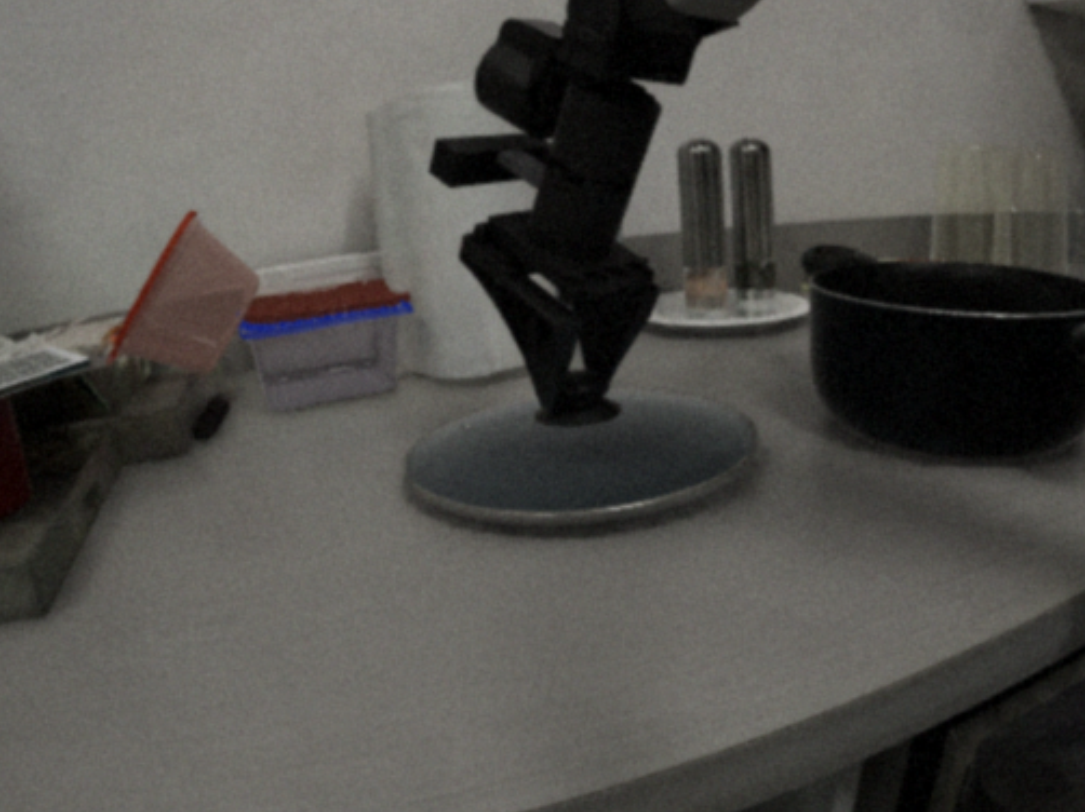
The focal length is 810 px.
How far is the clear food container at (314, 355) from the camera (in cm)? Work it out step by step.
True size ≈ 13.3 cm
Edges: (259, 377), (397, 353)
Size in the image = √((397 − 259)² + (377 − 353)²) = 140 px
Depth = focal length × true size ÷ size in the image = 810 × 13.3 ÷ 140 = 77.0 cm
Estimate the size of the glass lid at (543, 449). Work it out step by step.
True size ≈ 23.9 cm
Edges: (411, 449), (758, 449)
Size in the image = 758 − 411 = 347 px
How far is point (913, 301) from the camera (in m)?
0.668
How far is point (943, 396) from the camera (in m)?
0.470
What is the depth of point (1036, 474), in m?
0.462
